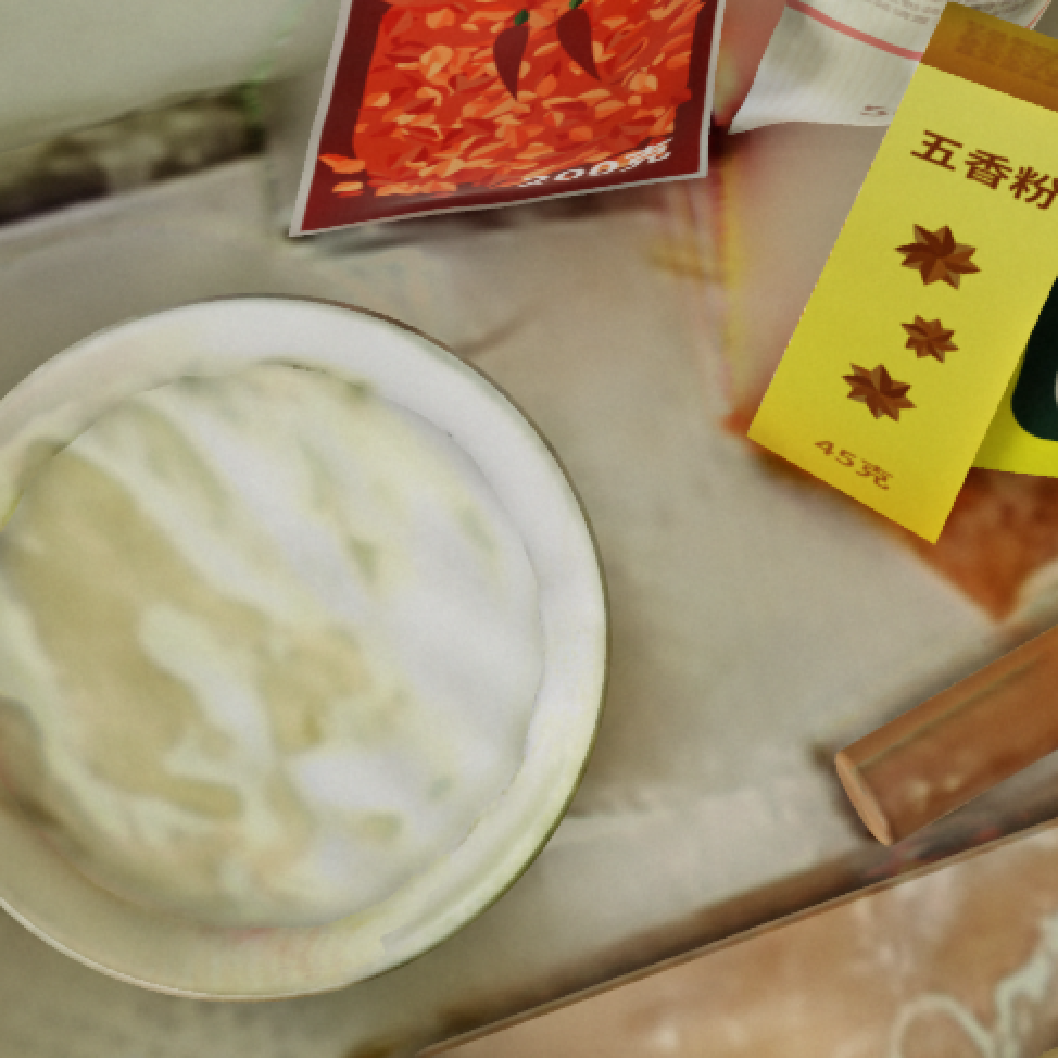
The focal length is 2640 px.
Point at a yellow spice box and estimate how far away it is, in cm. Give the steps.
Position in the image: (998, 213)
Edges: (845, 219), (1040, 308)
Apparent size = sqrt((1040 - 845)**2 + (308 - 219)**2) = 214 px
Physical size ~ 5.5 cm
Distance from the camera = focal length * physical size / apparent size = 2640 * 5.5 / 214 = 67.9 cm
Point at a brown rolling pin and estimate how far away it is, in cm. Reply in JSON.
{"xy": [974, 759], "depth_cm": 70.9}
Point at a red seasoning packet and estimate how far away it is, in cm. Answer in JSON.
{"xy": [574, 18], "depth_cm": 68.3}
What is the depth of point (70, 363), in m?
0.69
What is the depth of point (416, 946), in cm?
66.4
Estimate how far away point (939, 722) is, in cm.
71.2
